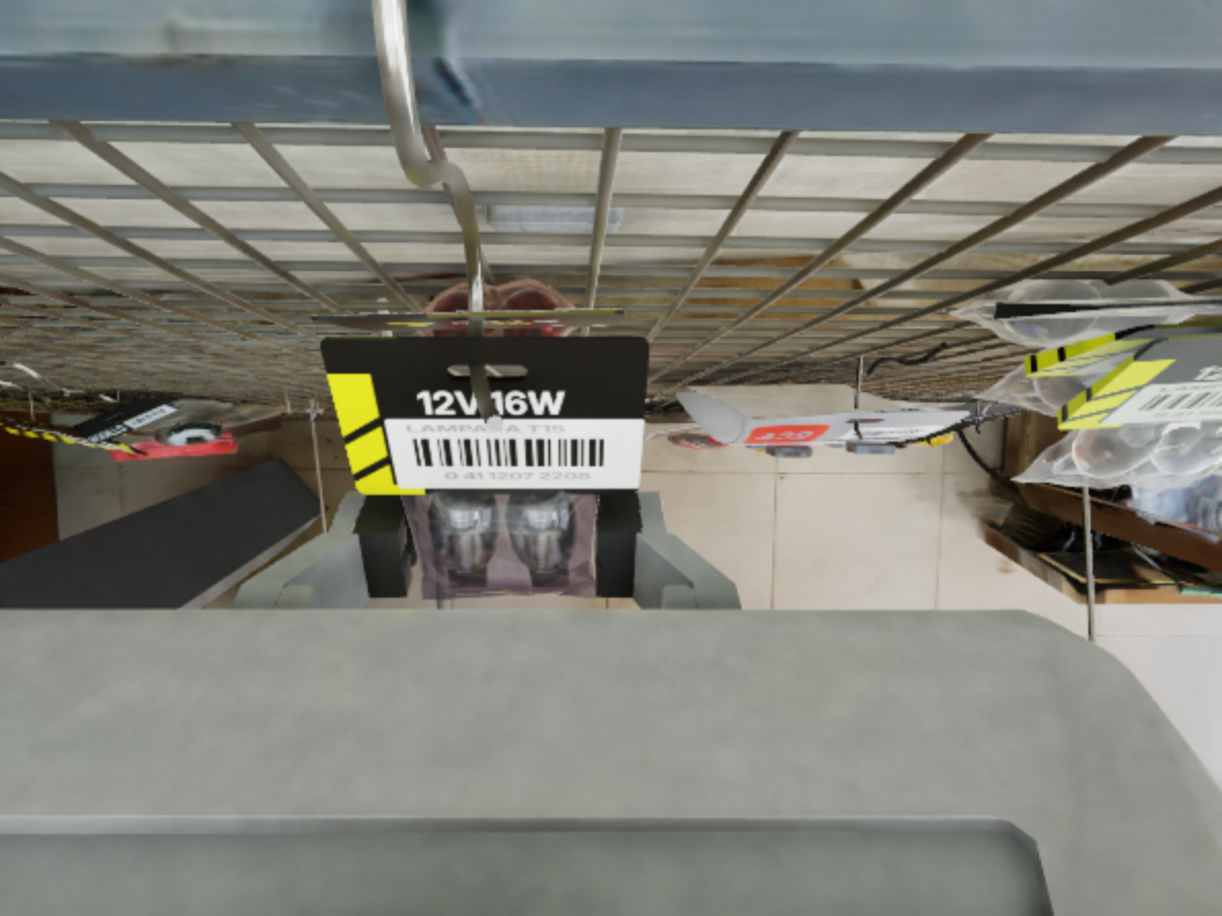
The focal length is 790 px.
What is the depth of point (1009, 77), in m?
0.078
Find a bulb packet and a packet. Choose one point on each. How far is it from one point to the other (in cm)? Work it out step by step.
Bulb packet: pixel (1091, 307), depth ≈ 14.9 cm
Packet: pixel (395, 444), depth ≈ 15.4 cm
Gap in the image plane ≈ 13.5 cm
Depth gap = 15.4 − 14.9 = 0.5 cm
Total distance = √(gap in the image plane² + depth gap²) = √(13.5² + 0.5²) = 13.5 cm
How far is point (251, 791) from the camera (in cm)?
10.1
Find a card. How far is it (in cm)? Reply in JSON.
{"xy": [707, 411], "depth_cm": 54.8}
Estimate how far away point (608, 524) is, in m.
0.164
